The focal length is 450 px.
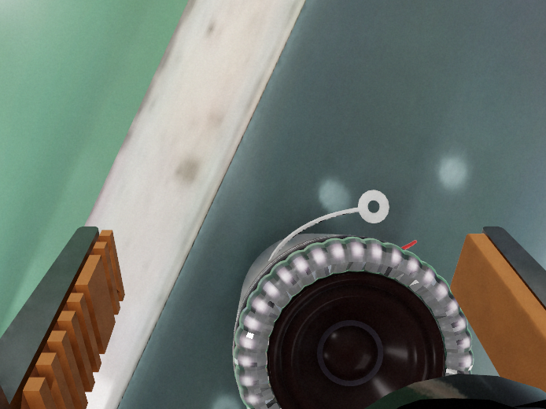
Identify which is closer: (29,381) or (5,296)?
(29,381)

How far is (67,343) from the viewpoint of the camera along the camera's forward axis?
6.1cm

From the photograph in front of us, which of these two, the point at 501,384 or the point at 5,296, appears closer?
the point at 501,384

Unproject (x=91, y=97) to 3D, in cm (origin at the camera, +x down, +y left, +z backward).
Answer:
(-5.2, 8.9, -22.1)

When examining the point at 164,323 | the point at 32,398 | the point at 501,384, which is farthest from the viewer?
the point at 164,323

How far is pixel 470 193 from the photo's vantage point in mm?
205

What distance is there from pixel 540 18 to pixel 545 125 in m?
0.047

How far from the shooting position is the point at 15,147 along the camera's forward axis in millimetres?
218

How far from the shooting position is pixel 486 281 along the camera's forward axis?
3.19 inches

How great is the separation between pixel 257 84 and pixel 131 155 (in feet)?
0.206

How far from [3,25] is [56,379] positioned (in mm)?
223

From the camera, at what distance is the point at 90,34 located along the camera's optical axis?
0.222 meters

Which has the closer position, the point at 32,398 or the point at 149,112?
the point at 32,398

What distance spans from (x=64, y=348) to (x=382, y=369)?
8.5cm

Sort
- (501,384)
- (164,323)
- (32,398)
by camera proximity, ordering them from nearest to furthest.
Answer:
(501,384), (32,398), (164,323)

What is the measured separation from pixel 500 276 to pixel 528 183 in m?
0.151

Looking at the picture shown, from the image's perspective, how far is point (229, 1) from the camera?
202mm

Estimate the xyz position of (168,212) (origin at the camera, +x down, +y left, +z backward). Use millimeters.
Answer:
(4, 46, -196)

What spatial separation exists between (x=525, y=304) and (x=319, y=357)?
59mm

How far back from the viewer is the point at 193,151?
198 mm

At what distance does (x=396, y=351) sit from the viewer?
0.117m

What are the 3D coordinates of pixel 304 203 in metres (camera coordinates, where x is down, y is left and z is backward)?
(0.000, -0.014, -0.201)

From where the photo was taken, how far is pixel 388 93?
0.674ft
